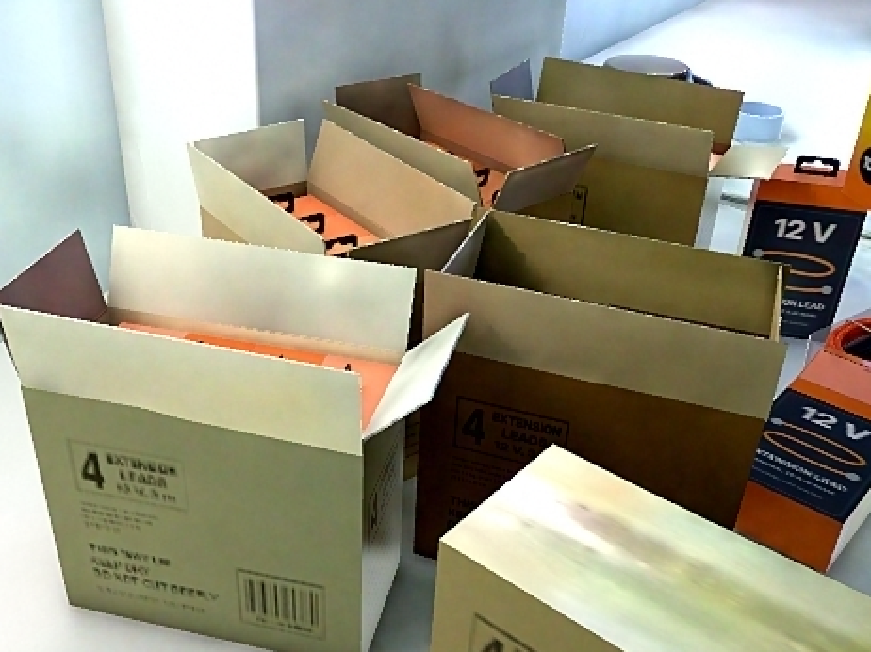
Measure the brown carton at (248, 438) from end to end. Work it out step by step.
Real size: about 25.6 cm
Opposite edges: (20, 387), (403, 473)
Size in pixels = sqrt((403 - 20)^2 + (473 - 387)^2) = 393 px
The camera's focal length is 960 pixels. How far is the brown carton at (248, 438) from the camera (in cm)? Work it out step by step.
Distance = focal length * real size / size in pixels = 960 * 25.6 / 393 = 62.5 cm
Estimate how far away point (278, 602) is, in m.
0.652
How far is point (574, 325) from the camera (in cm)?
61.0
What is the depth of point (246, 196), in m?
0.756
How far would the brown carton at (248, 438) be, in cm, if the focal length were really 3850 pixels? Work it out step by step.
Distance = focal length * real size / size in pixels = 3850 * 25.6 / 393 = 250.8 cm
